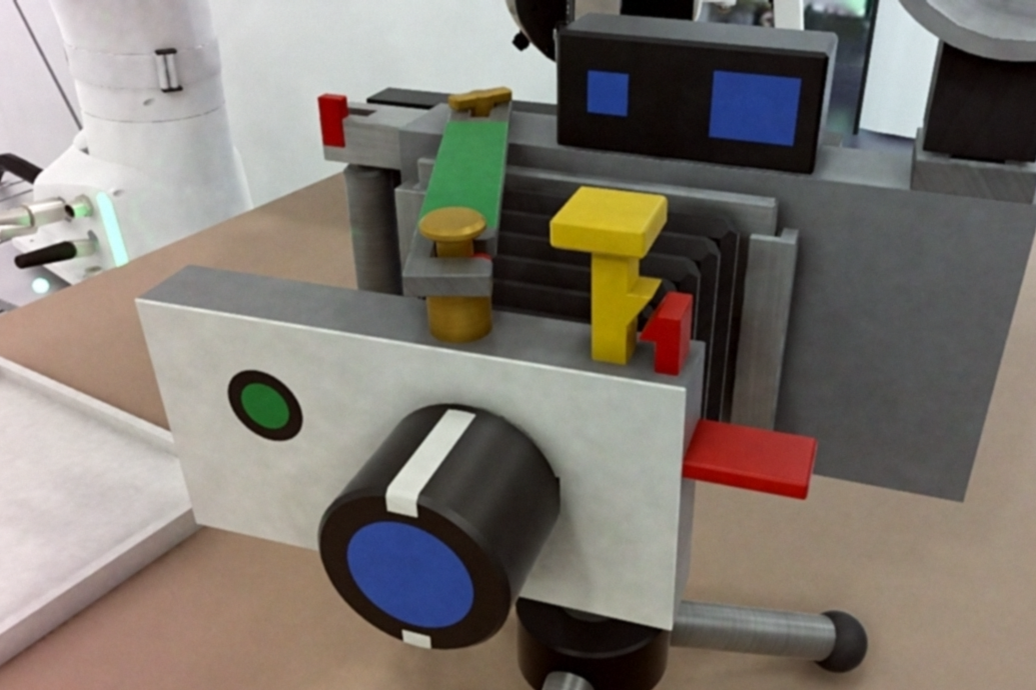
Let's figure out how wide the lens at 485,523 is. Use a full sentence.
To fit around the lens at 485,523, the fingers should spread 4.1cm.

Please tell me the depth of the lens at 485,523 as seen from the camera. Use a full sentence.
The lens at 485,523 has a depth from the camera of 14.9cm.

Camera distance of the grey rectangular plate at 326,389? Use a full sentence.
Seen from the camera, the grey rectangular plate at 326,389 lies at a depth of 17.6cm.

